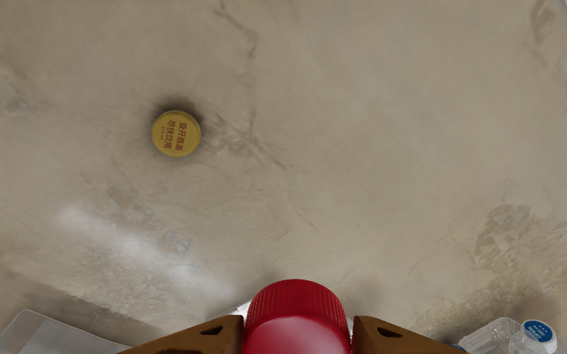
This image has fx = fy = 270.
**Question:** Is it the case that the point at (535,177) is closer to the camera than the point at (254,23)? Answer yes or no.
**Answer:** No.

**Question:** Is it the case that the point at (349,155) is closer to the camera than the point at (198,96)? Answer yes or no.
**Answer:** No.

**Question:** Given 10 inches, is the point at (375,68) nearer the camera than that? Answer yes or no.
**Answer:** Yes.

**Question:** Let me know whether the point at (221,75) is farther from the camera than 5.7 inches. Answer yes or no.
**Answer:** Yes.

**Question:** Measure the point at (80,280) to the point at (221,75), straight line. Answer in inches. Digits only.
**Answer:** 7.4

